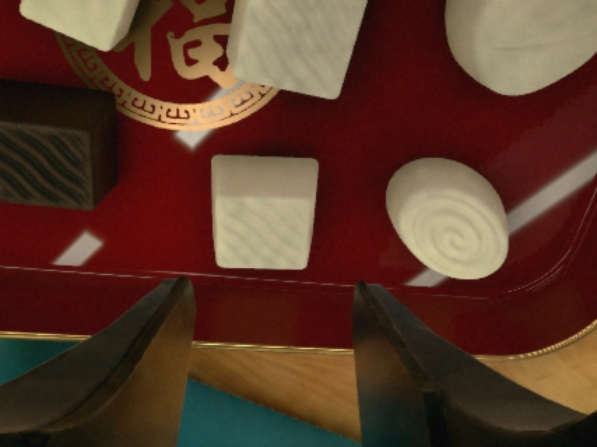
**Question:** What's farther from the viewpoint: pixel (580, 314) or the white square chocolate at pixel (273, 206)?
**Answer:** Pixel (580, 314).

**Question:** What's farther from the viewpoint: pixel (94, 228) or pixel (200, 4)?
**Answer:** Pixel (94, 228).

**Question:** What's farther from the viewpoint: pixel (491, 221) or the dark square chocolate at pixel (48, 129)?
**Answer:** Pixel (491, 221).

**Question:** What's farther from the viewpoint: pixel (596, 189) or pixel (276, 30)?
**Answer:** Pixel (596, 189).

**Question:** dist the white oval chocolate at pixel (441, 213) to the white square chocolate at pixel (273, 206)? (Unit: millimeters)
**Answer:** 42 mm.

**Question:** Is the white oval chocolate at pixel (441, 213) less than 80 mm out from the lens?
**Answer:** Nope.

